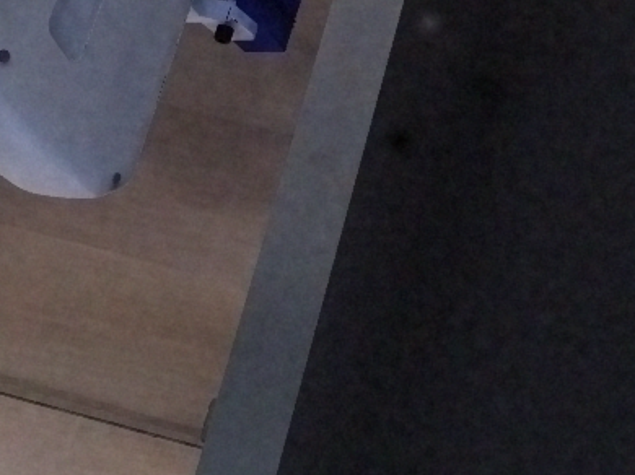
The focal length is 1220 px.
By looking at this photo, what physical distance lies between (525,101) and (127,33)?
0.412 ft

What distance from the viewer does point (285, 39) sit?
442 millimetres

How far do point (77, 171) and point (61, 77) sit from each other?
0.03 meters

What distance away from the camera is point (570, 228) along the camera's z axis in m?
0.28

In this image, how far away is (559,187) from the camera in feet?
0.94

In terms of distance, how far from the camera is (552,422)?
0.27m

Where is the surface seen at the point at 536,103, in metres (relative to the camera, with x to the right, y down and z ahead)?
(0.053, -0.032, 0.291)

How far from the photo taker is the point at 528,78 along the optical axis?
0.961 ft

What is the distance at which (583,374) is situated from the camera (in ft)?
0.90

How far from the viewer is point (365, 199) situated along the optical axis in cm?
28.6

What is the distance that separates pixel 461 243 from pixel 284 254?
4.1 centimetres

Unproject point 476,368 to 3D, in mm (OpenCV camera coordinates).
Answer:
(36, 29, 275)

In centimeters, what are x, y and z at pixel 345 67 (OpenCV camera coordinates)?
(0.7, -4.1, 29.5)

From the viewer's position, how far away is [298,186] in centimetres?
28.8

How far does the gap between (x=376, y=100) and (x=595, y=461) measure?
97 millimetres

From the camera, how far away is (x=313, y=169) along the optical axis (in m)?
0.29

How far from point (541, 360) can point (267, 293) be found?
0.208ft

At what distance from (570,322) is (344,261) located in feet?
0.17
